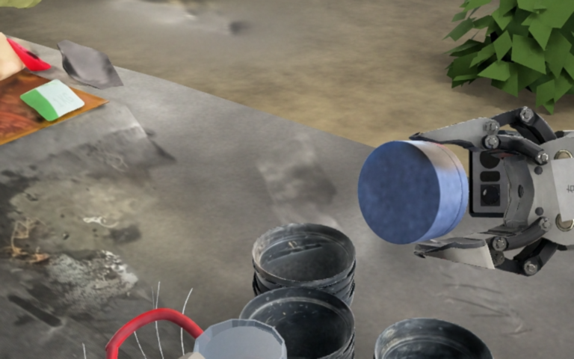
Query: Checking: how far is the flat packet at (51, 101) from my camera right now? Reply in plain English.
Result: The range from the camera to the flat packet at (51, 101) is 7ft.
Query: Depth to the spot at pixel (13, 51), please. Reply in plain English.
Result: The spot at pixel (13, 51) lies at roughly 7ft from the camera.
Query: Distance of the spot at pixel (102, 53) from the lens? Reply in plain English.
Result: The photo places the spot at pixel (102, 53) at a depth of 7ft.
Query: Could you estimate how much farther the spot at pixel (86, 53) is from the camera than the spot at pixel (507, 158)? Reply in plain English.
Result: Along the viewing axis, the spot at pixel (86, 53) lies beyond the spot at pixel (507, 158) by 6ft.
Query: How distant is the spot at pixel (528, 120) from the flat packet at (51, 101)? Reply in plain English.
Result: Taking depth into account, the flat packet at (51, 101) and the spot at pixel (528, 120) are 6ft apart.
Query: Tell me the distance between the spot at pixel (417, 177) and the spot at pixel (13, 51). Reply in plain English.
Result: Taking depth into account, the spot at pixel (417, 177) and the spot at pixel (13, 51) are 7ft apart.
